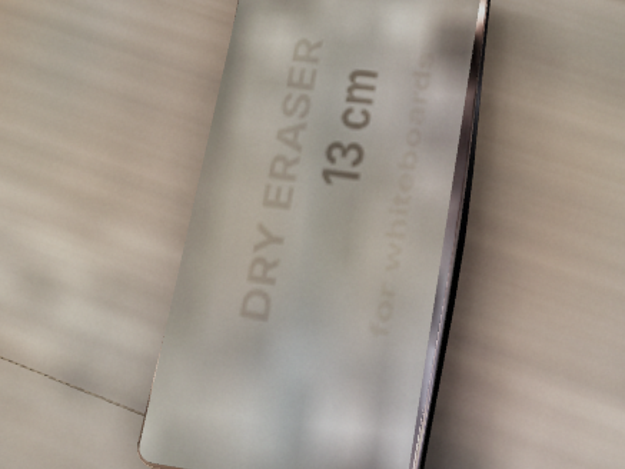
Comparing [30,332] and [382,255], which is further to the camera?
[30,332]

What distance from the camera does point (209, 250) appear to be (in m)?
0.232

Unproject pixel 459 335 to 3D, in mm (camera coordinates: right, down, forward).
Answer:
(33, 23, 255)

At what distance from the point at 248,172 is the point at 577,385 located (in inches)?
3.38

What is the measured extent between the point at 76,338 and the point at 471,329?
91 mm

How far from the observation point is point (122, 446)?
25.4 cm

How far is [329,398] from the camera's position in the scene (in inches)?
8.67

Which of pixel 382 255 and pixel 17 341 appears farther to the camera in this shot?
pixel 17 341

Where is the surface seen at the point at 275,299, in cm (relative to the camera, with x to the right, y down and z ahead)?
(-0.7, 1.3, 22.8)

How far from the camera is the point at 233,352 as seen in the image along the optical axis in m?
0.225

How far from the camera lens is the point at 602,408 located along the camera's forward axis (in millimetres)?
247

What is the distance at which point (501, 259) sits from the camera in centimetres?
26.0

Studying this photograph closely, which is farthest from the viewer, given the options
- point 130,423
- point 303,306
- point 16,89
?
point 16,89

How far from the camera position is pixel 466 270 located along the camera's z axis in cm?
26.0

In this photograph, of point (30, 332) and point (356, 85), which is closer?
point (356, 85)

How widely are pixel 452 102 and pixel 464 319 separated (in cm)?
5.0

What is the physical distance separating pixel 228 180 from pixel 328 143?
22 millimetres

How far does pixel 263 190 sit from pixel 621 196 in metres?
0.086

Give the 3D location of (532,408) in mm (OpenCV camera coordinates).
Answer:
(48, 38, 248)

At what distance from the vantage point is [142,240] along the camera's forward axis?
0.269 m

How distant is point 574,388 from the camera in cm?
24.9

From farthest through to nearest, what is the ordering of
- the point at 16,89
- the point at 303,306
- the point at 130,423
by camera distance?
the point at 16,89 → the point at 130,423 → the point at 303,306
